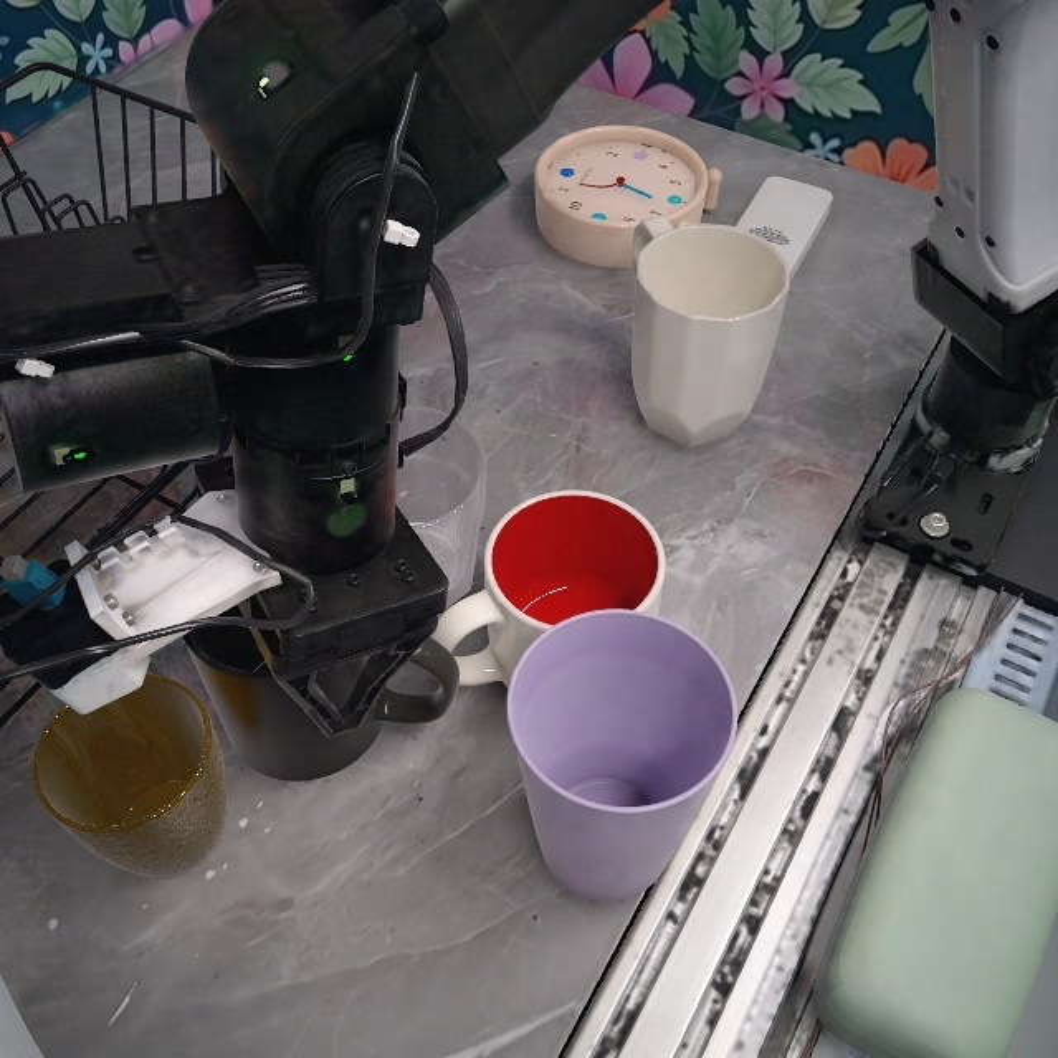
(1) How far into the scene is the cream white cup at <710, 309>, counting from the camera, in millimeters?
Solution: ~674 millimeters
(2) What's the grasp width for the purple cup at <614, 716>, in millimeters?
Solution: ~84 millimeters
(3) What's the grasp width for the cream white cup at <710, 309>, in millimeters?
Solution: ~80 millimeters
